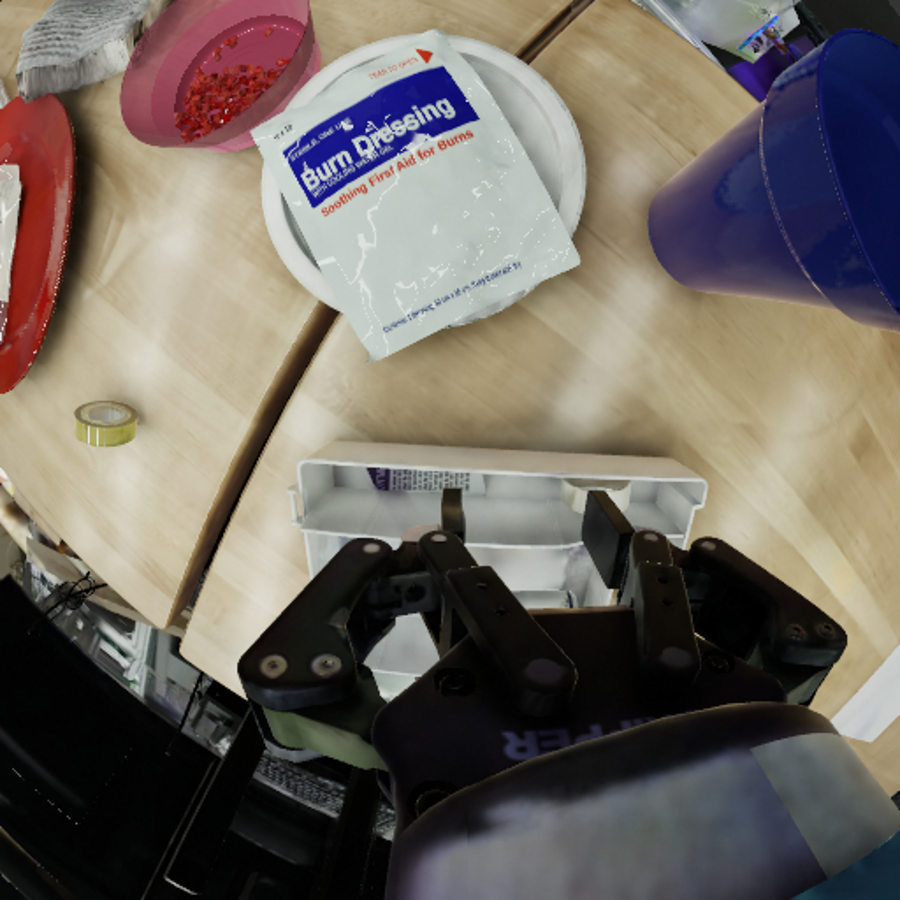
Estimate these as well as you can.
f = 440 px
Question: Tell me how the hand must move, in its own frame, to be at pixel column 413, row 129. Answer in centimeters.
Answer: left by 4.4, up by 15.9, forward by 3.7

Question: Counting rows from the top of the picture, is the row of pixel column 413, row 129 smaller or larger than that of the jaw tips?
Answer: Smaller.

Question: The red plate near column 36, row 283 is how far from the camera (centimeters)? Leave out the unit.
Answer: 21.7

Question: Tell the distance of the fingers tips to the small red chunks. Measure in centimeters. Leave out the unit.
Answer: 29.9

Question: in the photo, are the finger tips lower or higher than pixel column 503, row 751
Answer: Higher.

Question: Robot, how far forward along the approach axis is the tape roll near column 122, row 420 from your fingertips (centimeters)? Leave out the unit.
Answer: 6.5

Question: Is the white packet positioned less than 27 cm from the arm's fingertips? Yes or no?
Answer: Yes.

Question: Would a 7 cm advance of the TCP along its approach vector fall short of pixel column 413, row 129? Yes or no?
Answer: No.

